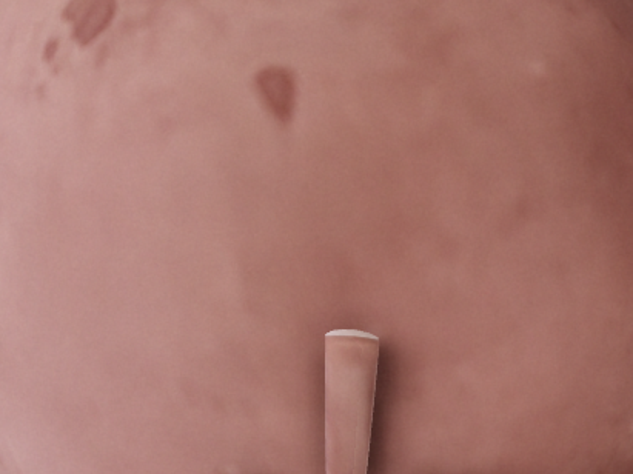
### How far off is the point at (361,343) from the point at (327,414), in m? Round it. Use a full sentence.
The distance of the point at (327,414) from the point at (361,343) is about 0.02 m.

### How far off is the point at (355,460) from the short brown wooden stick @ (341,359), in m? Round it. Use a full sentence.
The distance of the short brown wooden stick @ (341,359) from the point at (355,460) is about 0.03 m.

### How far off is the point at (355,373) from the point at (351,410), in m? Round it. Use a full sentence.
The distance of the point at (351,410) from the point at (355,373) is about 0.01 m.

